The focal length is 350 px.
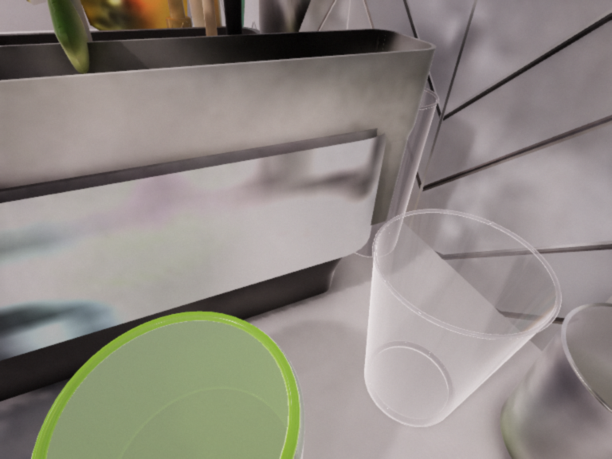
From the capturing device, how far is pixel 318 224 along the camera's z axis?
185 millimetres

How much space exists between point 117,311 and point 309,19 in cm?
38.5

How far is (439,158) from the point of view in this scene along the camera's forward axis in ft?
0.90

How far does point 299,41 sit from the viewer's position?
6.85 inches

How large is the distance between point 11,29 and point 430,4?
112.3 cm

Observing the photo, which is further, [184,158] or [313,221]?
[313,221]

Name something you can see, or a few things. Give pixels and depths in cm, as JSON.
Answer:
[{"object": "clear glass", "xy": [465, 265], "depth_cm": 18.5}]

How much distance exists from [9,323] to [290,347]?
0.474 ft

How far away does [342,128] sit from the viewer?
0.16 metres

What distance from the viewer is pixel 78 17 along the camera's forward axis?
136 mm

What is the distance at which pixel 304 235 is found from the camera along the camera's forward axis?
185 millimetres

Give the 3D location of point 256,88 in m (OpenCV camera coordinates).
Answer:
(-0.019, -0.053, 0.132)

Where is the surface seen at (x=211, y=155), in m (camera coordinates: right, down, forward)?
(-0.038, -0.030, 0.140)

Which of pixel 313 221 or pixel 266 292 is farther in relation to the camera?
pixel 266 292

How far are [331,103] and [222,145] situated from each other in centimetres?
5.0

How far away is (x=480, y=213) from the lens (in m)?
0.25

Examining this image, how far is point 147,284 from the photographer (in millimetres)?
161

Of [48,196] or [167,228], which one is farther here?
[167,228]
